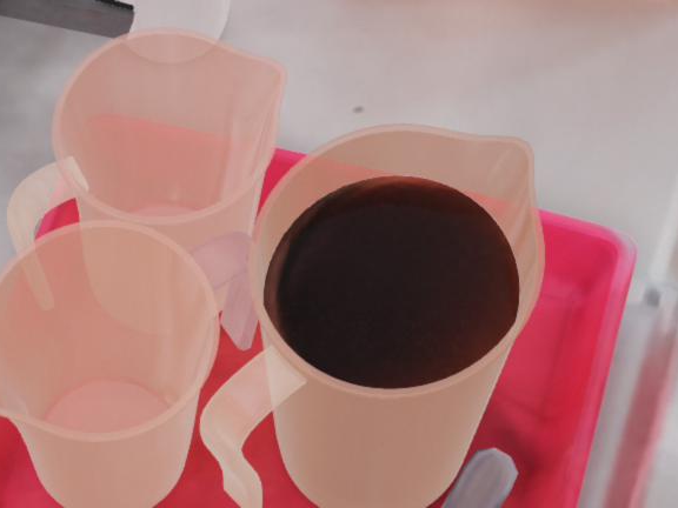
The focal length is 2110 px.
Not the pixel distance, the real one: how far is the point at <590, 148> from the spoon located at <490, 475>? 31.6 centimetres
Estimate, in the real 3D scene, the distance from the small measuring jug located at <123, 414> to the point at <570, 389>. 20.2 centimetres
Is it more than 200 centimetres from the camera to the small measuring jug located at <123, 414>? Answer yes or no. No
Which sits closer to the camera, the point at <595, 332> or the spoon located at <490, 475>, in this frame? The spoon located at <490, 475>
